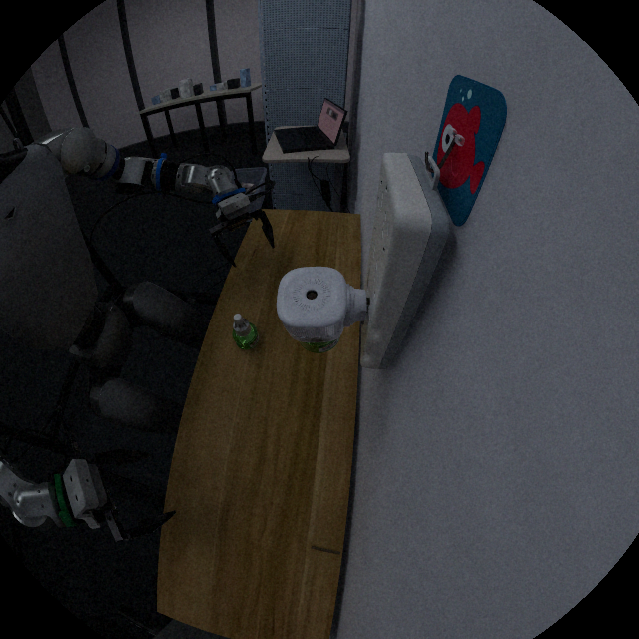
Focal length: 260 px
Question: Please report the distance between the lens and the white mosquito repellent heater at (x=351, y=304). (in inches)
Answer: 7.9 in.

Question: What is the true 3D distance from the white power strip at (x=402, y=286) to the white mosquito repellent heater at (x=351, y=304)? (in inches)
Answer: 2.5 in.

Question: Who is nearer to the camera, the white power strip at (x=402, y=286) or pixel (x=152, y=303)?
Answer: The white power strip at (x=402, y=286).

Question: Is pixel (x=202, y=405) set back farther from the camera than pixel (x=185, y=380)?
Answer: No.

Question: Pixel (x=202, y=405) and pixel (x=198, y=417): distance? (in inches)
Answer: 0.9 in.

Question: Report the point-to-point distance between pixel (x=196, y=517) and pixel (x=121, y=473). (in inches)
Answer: 38.2 in.

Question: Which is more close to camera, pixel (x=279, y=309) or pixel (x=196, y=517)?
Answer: Pixel (x=279, y=309).

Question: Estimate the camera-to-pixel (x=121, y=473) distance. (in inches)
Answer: 32.6 in.

